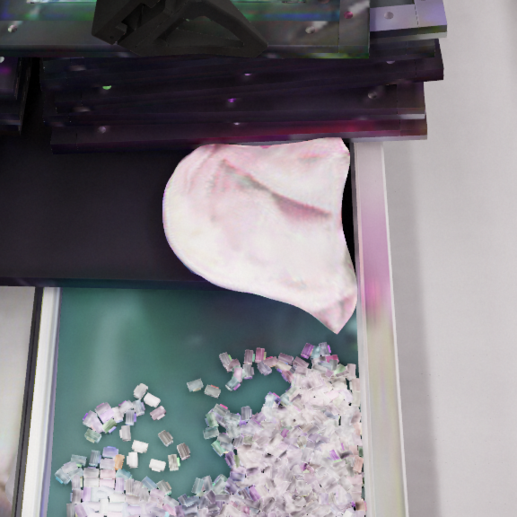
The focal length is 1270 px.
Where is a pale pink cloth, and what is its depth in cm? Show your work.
Location: (253, 232)
Edge pixels: (169, 245), (343, 235)
Size in pixels = √((343 − 169)² + (245 − 235)²) = 174 px
Actual size ≈ 11.7 cm
Depth = focal length × actual size ÷ size in pixels = 1270 × 11.7 ÷ 174 = 85.4 cm
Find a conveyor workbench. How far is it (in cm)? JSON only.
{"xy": [39, 486], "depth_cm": 79.4}
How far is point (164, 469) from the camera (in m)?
0.798
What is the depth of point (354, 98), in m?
0.870
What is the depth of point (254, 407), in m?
0.819
